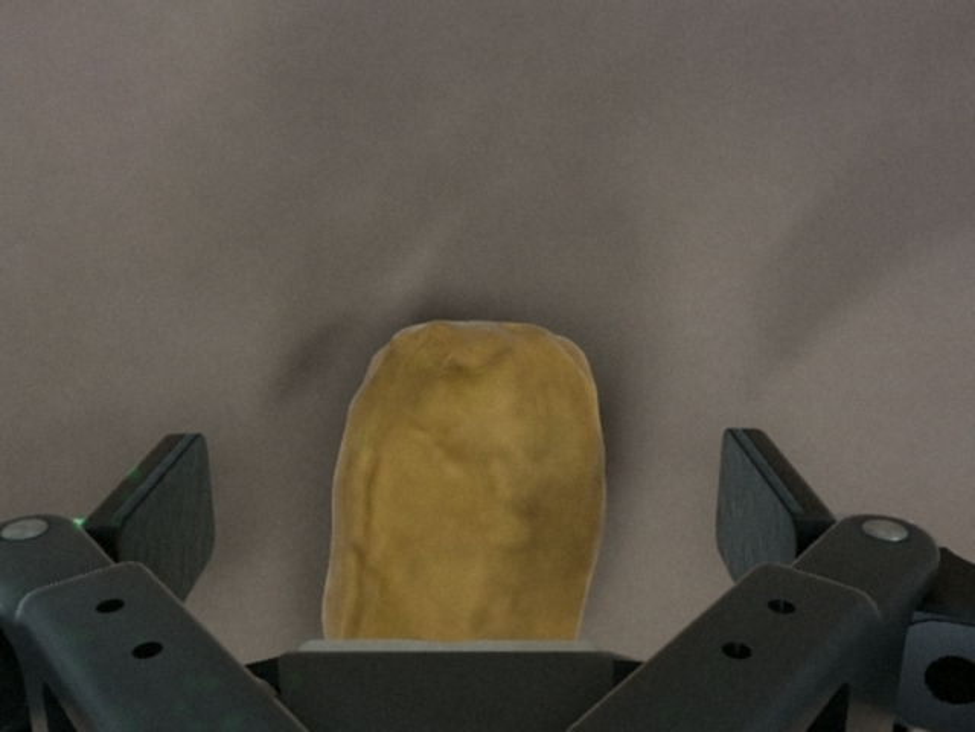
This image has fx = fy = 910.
* **L/R offset from the gripper to pixel (852, 212) (cm; use signs: + is right):** 7
* **sideways offset of pixel (620, 241) from fingertips (cm; use signs: + is right):** 3
* **pixel (902, 104) lateral offset from the gripper axis (cm; count right as positive):** 8
* **distance camera to pixel (902, 104) (cm):** 17
* **wrist frame vert delta from the tool axis to pixel (852, 212) (cm; use signs: + is down):** -4
